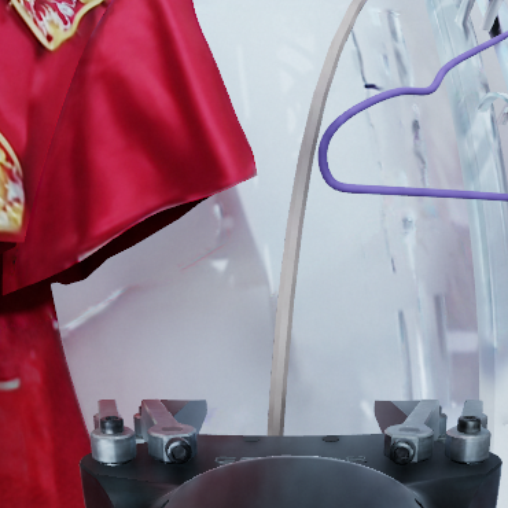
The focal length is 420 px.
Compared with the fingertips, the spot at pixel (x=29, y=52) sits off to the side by 0.22 m left.
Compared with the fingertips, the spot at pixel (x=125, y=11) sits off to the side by 0.18 m left.
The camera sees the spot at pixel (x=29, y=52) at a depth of 0.27 m.
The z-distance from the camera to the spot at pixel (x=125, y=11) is 0.36 m.
